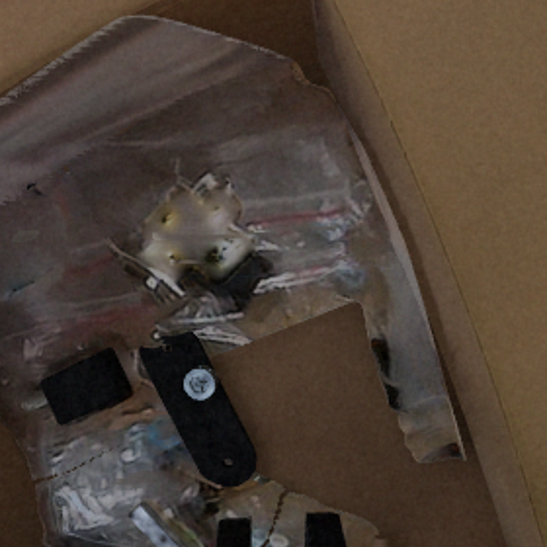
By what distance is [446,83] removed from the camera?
0.567 feet

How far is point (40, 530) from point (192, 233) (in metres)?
0.180

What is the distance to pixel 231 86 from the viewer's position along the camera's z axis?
0.278 meters

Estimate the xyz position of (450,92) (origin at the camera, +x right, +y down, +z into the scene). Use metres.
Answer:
(0.049, -0.051, 0.173)

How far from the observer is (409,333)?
0.896 ft

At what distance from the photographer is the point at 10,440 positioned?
0.326m

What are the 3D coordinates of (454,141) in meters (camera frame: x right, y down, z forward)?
(0.050, -0.037, 0.175)

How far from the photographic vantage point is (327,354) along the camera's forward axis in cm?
31.1

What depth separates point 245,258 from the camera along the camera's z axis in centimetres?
30.3

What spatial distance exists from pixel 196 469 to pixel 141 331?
0.074 metres

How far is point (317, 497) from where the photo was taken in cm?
31.4

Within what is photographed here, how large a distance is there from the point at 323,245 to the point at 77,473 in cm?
15.9

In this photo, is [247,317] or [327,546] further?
[247,317]

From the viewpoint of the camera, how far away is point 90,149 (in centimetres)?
27.7

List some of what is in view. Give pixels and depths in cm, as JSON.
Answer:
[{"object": "loose block", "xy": [73, 383], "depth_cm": 29.1}]

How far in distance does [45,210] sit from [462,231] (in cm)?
18.9
